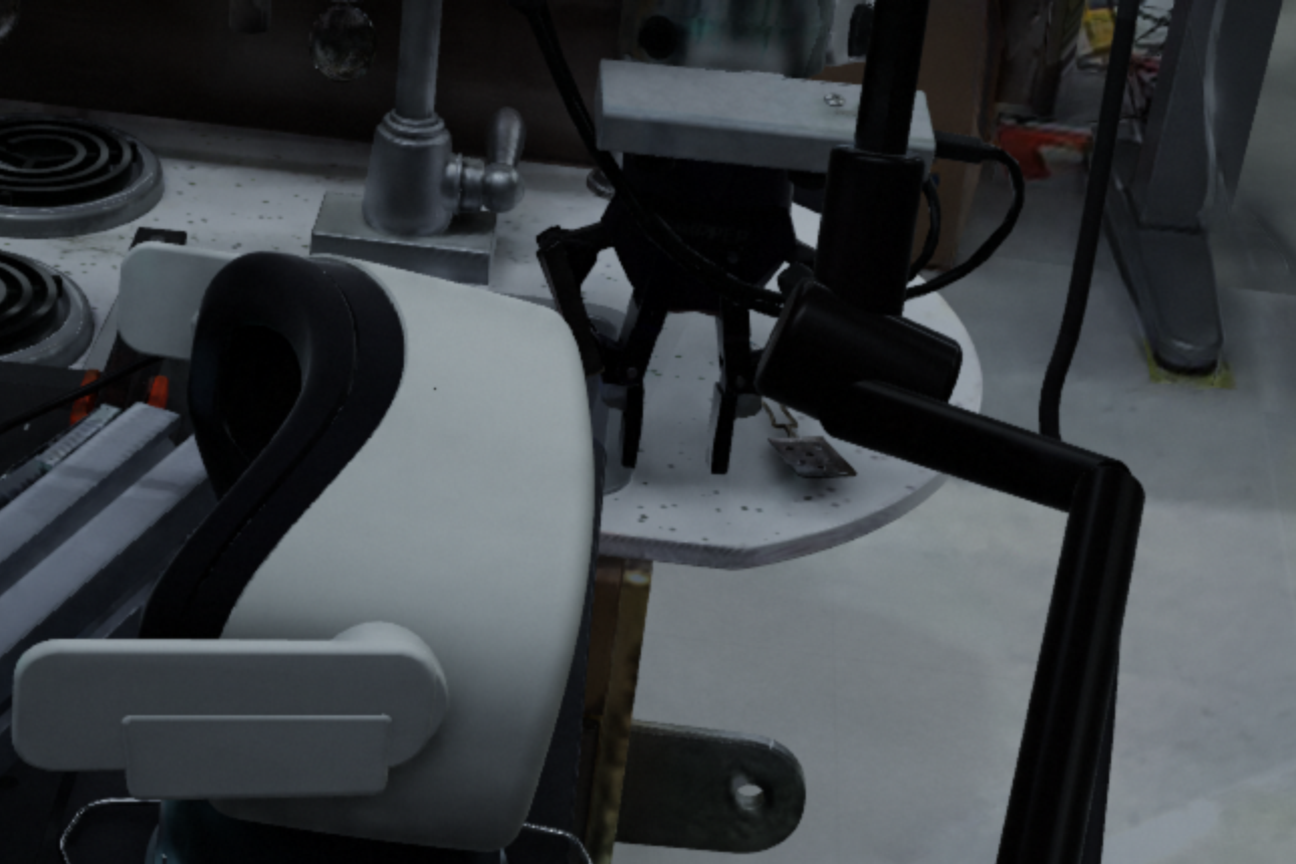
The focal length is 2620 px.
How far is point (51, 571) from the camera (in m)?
0.709
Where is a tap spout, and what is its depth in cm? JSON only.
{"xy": [412, 73], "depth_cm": 128.4}
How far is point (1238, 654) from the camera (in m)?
2.156
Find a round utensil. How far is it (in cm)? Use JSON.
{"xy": [330, 49], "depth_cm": 137.5}
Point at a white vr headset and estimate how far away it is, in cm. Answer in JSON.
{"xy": [304, 597], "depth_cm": 54.7}
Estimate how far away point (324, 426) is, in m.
0.579
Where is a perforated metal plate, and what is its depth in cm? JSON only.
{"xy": [816, 443], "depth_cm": 120.5}
